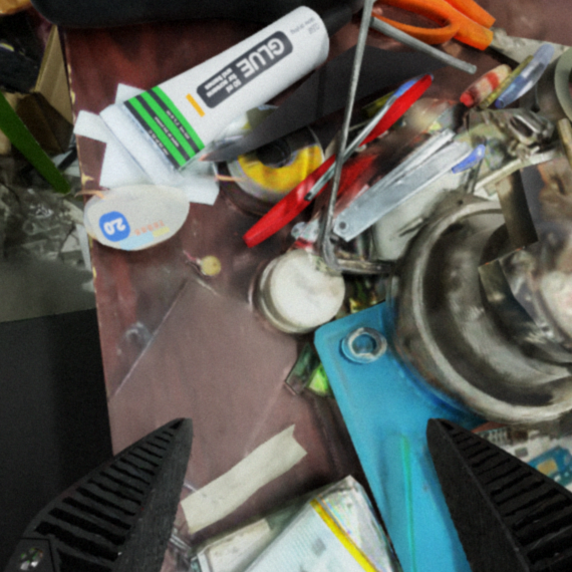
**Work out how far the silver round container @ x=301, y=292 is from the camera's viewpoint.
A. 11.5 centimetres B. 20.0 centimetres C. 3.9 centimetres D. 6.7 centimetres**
B

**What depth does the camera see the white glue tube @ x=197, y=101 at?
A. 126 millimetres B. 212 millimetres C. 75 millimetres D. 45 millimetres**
B

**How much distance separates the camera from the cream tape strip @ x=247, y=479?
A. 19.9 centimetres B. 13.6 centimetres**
A

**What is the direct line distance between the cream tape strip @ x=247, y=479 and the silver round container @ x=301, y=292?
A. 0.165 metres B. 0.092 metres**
B

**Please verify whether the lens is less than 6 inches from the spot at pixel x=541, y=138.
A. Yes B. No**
B

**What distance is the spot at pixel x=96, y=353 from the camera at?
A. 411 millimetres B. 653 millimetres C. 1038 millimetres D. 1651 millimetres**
B

